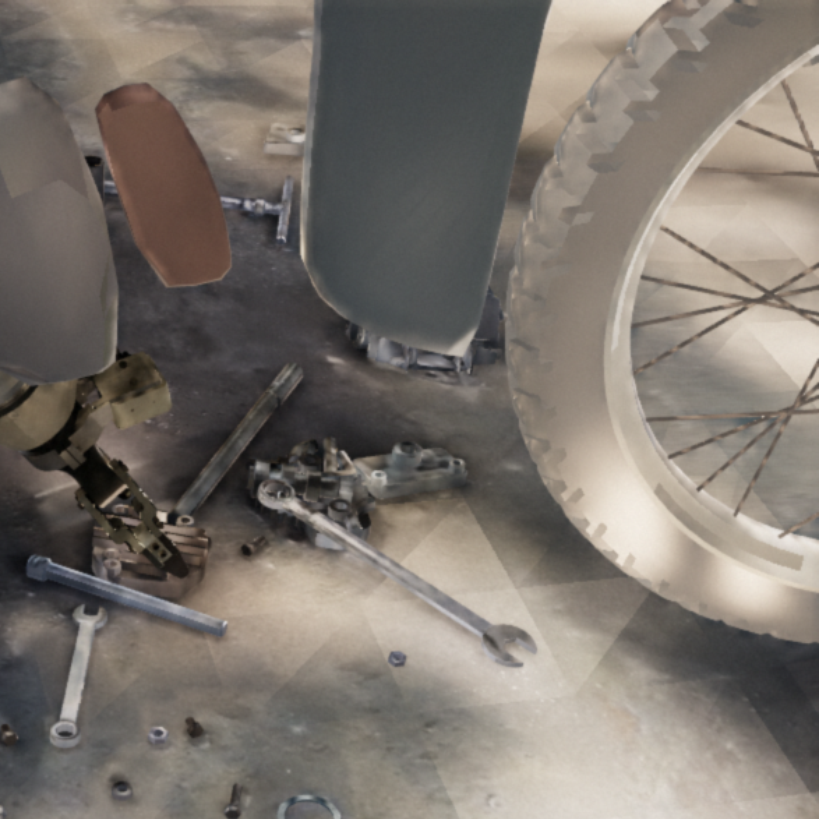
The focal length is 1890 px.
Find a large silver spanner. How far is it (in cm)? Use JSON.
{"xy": [313, 518], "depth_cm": 140.8}
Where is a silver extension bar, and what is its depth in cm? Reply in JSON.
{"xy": [161, 609], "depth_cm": 133.6}
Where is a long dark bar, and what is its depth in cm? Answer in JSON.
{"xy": [218, 470], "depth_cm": 147.7}
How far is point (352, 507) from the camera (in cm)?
143.1
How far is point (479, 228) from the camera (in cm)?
111.5
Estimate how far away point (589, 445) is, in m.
1.131
